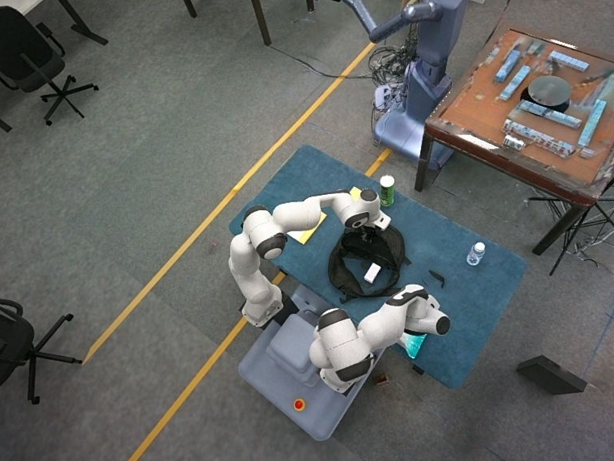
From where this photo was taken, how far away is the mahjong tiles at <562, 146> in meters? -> 2.04 m
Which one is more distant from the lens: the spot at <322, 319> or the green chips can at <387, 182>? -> the green chips can at <387, 182>
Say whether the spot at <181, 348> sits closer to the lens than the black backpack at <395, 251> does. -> no
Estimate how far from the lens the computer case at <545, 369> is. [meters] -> 2.02 m
